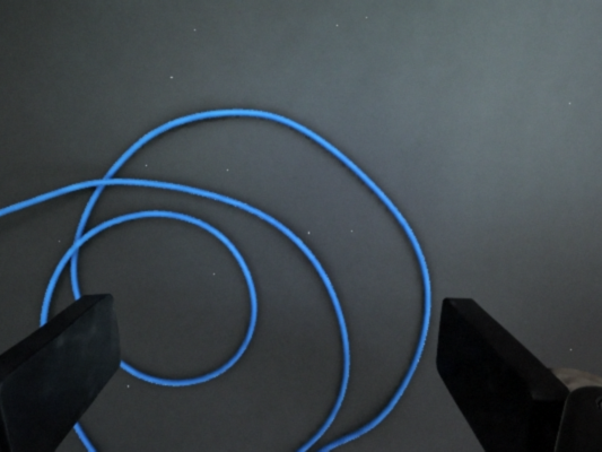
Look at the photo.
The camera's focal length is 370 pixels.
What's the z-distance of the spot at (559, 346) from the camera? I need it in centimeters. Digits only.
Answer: 39
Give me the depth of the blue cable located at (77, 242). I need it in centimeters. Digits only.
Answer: 40
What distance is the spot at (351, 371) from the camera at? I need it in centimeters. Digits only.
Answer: 41
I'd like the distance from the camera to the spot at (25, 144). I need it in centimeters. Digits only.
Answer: 40
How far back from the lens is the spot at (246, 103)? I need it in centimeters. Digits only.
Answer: 38
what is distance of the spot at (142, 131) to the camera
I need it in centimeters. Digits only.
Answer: 39
